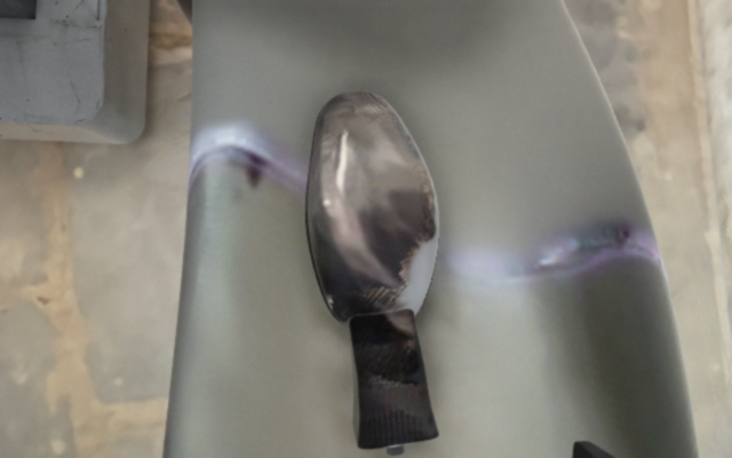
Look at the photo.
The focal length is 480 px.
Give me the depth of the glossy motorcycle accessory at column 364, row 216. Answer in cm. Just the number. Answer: 18.6
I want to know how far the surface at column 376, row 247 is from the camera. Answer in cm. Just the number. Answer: 18.9
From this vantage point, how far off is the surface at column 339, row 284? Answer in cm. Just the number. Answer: 19.6
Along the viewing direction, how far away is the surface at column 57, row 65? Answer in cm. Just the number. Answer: 86.4
